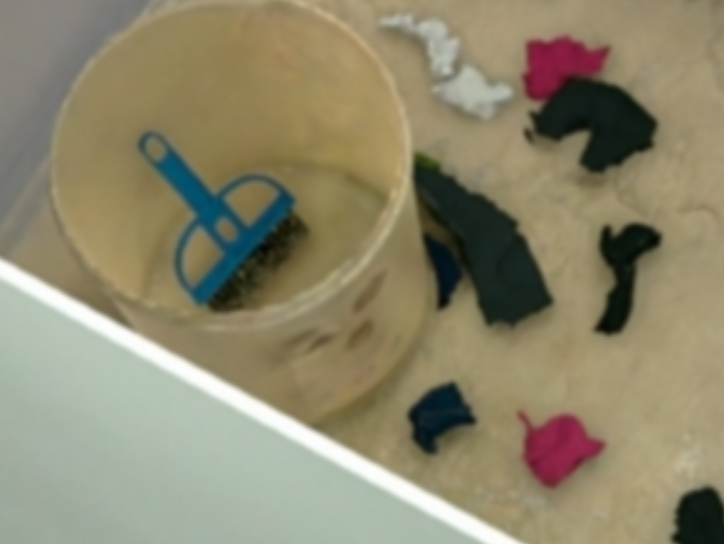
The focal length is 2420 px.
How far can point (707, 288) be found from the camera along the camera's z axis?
5.662ft

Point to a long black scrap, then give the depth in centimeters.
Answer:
[455,208], 175.7 centimeters

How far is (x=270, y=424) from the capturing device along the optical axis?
2.462ft

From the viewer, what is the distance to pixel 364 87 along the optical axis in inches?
63.85

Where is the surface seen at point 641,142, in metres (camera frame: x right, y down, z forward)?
(0.202, -0.094, 1.762)

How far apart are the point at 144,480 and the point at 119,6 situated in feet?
3.08

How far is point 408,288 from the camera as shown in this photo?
164.9 centimetres

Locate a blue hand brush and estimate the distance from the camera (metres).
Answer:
(273, 260), 1.754 metres

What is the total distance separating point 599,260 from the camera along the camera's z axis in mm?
1745

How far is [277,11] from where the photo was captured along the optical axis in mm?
1594

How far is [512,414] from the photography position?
1708 millimetres

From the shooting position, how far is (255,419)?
29.68 inches

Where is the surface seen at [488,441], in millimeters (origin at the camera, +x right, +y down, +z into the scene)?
(89, 119, 1703)

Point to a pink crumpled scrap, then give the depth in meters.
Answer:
(557, 63), 1.791 meters
